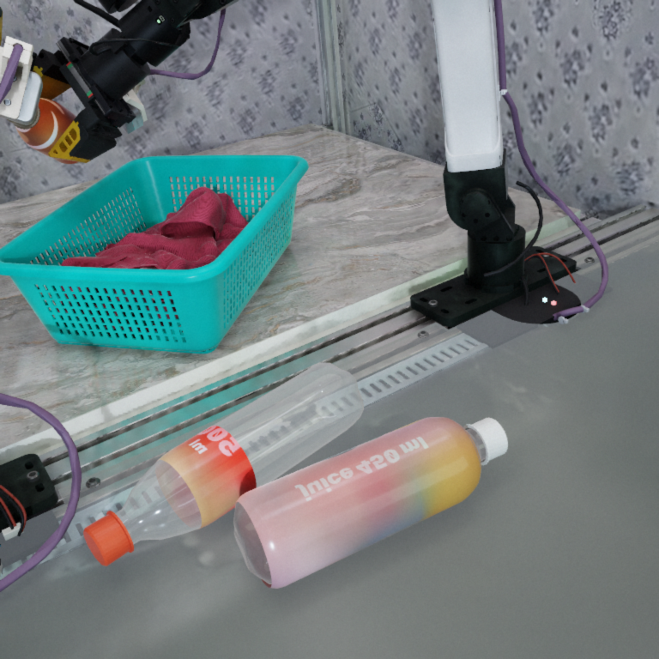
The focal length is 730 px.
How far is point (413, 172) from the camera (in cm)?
119.8
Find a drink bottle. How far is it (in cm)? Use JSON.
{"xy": [326, 510], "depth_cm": 47.2}
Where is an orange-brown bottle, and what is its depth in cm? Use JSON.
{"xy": [55, 125], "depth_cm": 78.3}
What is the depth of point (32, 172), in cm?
126.2
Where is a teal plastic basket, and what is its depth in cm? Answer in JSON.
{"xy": [249, 259], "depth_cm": 80.4}
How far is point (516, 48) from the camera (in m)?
1.09
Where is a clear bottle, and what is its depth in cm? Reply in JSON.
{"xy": [250, 442], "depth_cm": 54.3}
